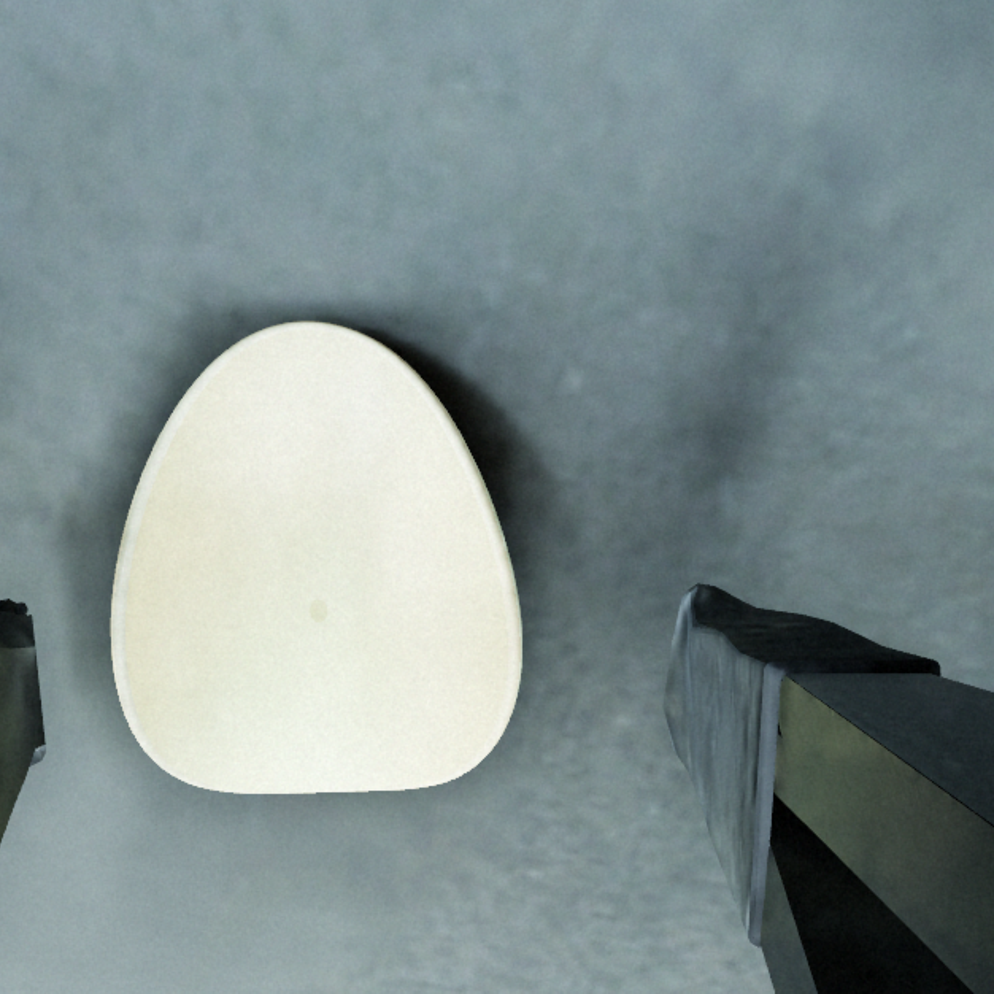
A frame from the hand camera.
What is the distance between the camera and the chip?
approx. 16cm
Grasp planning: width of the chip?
approx. 3cm
